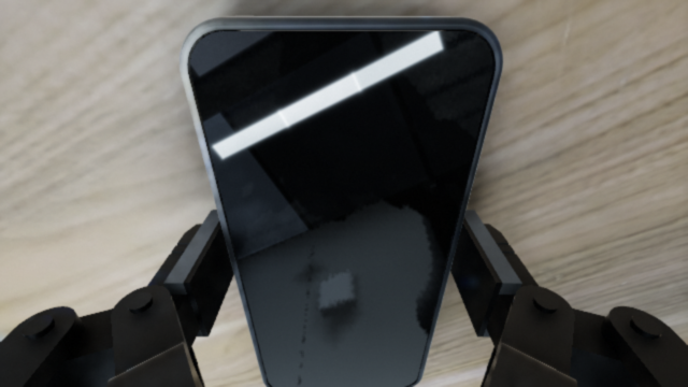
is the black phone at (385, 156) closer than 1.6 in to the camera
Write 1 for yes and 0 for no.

0

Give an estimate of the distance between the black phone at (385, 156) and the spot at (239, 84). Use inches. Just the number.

1.7

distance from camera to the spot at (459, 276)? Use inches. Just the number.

4.1

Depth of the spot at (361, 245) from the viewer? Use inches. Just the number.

4.1

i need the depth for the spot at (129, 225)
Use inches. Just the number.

5.0

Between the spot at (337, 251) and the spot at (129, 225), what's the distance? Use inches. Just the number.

3.5

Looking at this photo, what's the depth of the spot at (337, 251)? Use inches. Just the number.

4.1

